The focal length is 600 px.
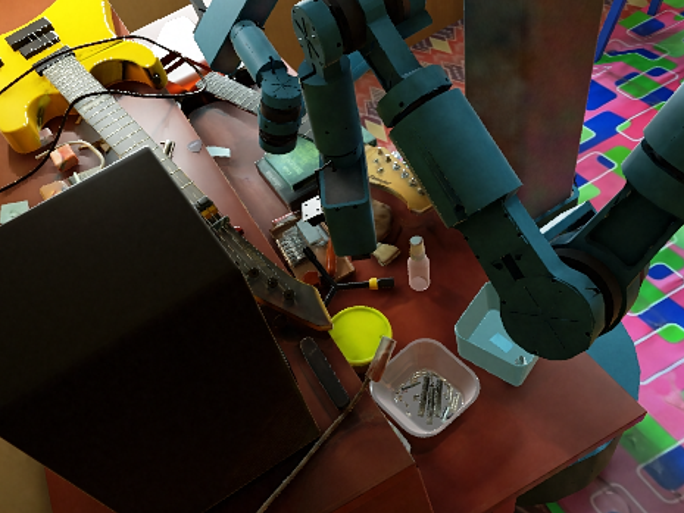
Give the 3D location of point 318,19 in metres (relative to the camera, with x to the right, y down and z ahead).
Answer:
(-0.020, -0.189, 0.474)

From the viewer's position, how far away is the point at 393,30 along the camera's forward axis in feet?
1.61

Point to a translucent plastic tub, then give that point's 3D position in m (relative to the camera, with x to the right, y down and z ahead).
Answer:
(425, 350), at (0.112, 0.129, 0.836)

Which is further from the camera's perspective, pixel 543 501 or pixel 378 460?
pixel 543 501

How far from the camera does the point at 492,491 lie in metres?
0.74

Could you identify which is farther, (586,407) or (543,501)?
(543,501)

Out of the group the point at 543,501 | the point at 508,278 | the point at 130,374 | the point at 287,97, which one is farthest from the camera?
the point at 543,501

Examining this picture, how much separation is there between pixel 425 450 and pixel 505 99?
0.47 m

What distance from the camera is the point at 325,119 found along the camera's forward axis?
0.55m

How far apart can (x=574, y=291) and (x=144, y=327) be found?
1.026ft

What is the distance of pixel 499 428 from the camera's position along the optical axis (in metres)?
0.79

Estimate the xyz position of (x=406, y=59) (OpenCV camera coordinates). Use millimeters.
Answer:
(50, -159, 488)

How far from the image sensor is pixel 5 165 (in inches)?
34.63

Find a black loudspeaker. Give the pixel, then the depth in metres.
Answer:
(68,374), 0.317 metres

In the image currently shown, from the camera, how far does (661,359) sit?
1692 millimetres

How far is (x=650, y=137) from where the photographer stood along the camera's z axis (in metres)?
0.44

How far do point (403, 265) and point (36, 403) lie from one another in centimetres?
71.4

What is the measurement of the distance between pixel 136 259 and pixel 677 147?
0.36m

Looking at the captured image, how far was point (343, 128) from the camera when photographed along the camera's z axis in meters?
0.56

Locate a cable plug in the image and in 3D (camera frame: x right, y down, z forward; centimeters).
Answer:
(383, 354), at (3.4, 8.6, 53.1)
